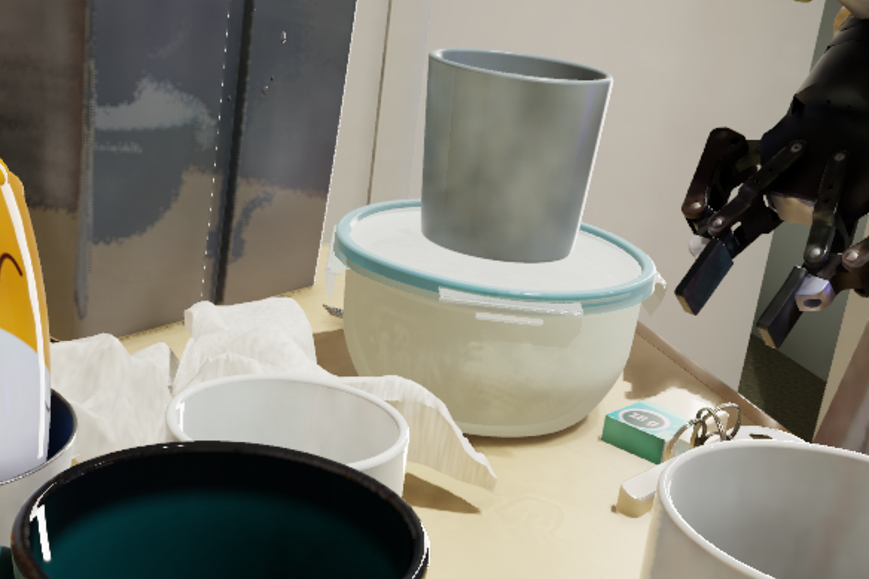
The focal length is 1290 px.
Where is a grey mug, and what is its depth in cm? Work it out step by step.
Position in the image: (491, 164)
Edges: (424, 146), (593, 167)
Size in pixels = √((593 − 424)² + (167 − 146)²) = 170 px
True size ≈ 8.2 cm
Distance = focal length × true size / size in pixels = 1290 × 8.2 / 170 = 62.2 cm
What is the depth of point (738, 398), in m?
0.728
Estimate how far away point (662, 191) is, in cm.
232.7
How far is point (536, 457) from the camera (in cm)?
61.4
